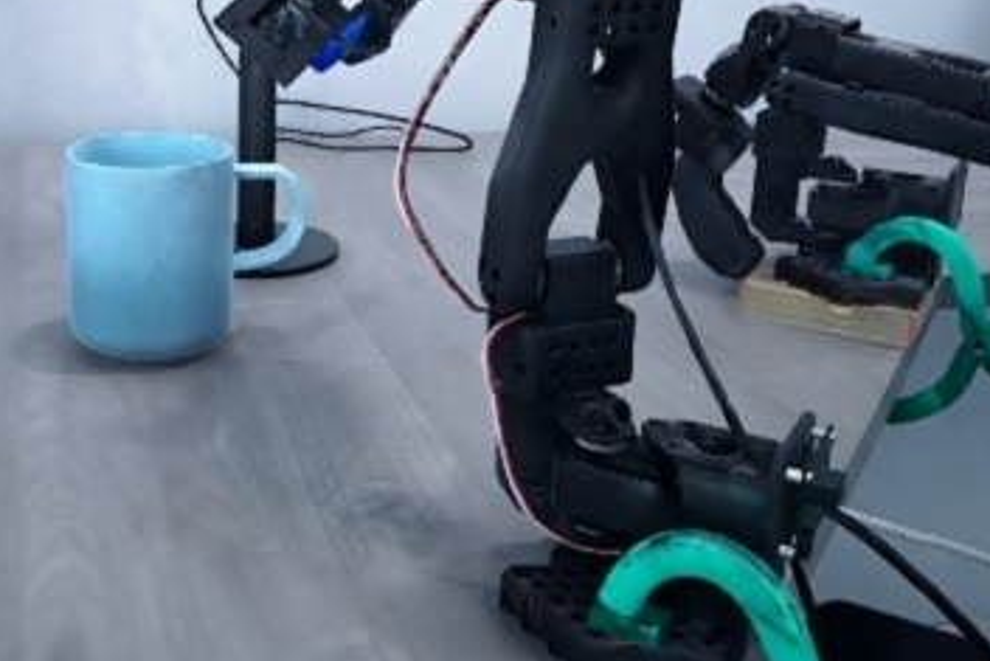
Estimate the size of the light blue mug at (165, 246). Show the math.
Physical size ≈ 12.8 cm
Opposite edges: (68, 246), (294, 246)
Apparent size = 294 - 68 = 226 px
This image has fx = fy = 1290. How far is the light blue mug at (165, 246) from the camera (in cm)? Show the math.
Distance = focal length · physical size / apparent size = 1290 · 12.8 / 226 = 73.1 cm
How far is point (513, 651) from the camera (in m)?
0.463
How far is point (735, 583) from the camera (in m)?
0.426
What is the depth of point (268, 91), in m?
0.881
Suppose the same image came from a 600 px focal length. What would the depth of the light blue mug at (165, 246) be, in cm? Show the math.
Distance = focal length · physical size / apparent size = 600 · 12.8 / 226 = 34.0 cm
